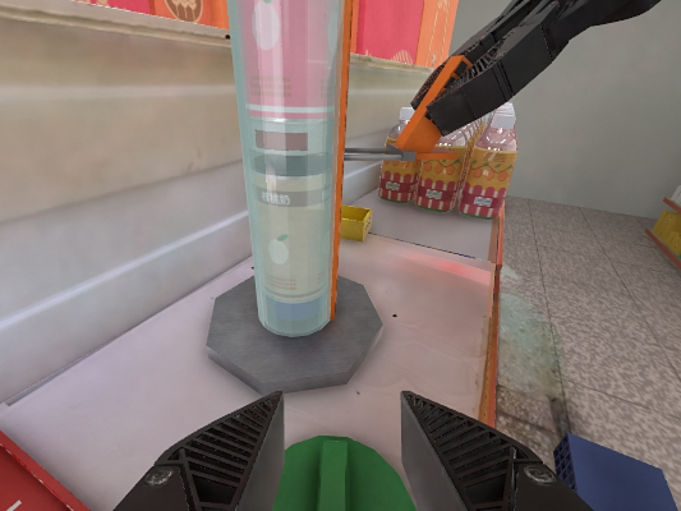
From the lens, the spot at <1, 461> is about 181 mm away.
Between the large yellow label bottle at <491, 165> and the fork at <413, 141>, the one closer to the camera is the fork.
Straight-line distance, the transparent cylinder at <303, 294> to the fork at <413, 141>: 145 mm.
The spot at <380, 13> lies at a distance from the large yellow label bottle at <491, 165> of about 416 mm.
